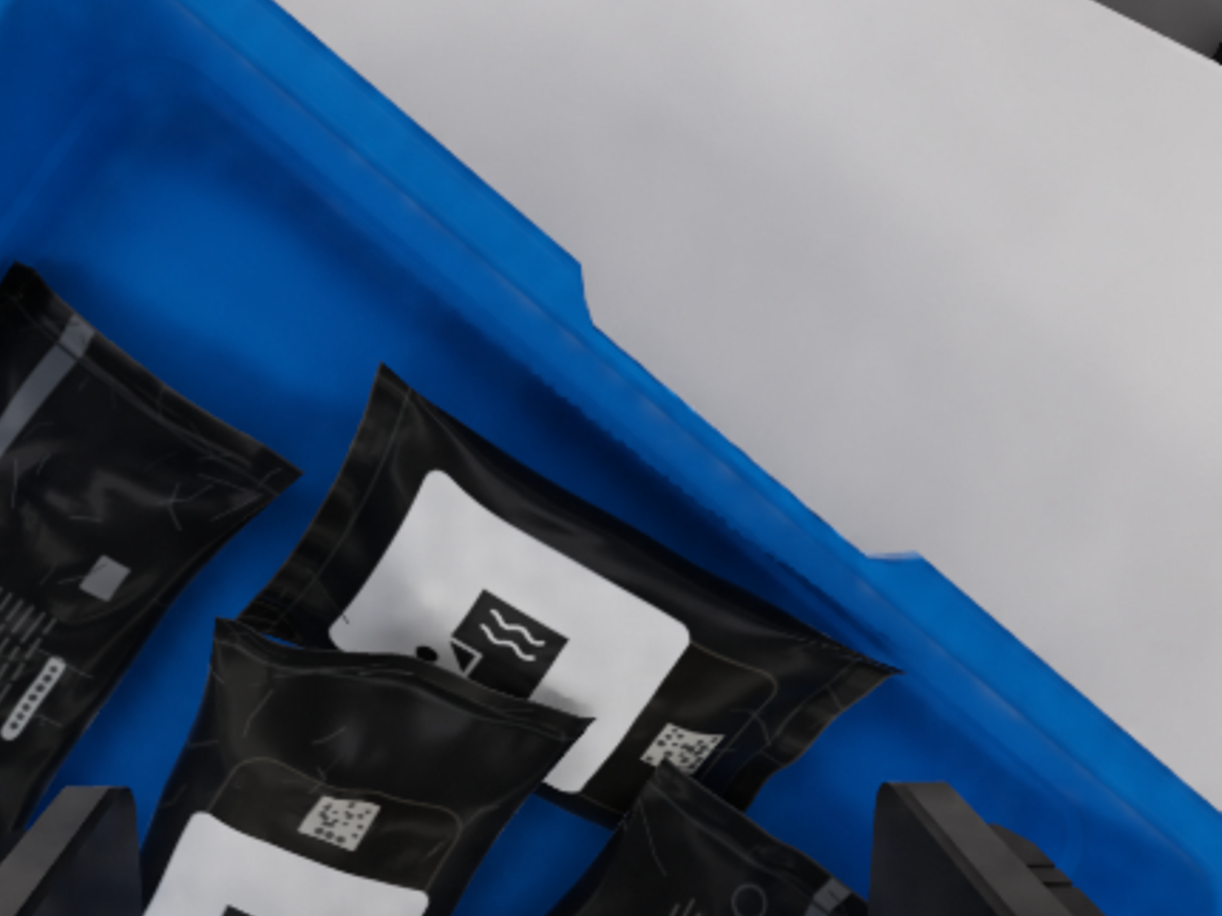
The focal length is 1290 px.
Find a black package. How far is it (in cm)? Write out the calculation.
Position in the image: (347, 903)
Edge pixels: (156, 801), (456, 905)
Span in pixels = sqrt((456 - 156)^2 + (905 - 801)^2) = 318 px
Real span: about 7.5 cm
Distance from the camera = focal length * real span / span in pixels = 1290 * 7.5 / 318 = 30.4 cm
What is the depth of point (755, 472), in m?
0.248
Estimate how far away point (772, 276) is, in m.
0.313
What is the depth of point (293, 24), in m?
0.230
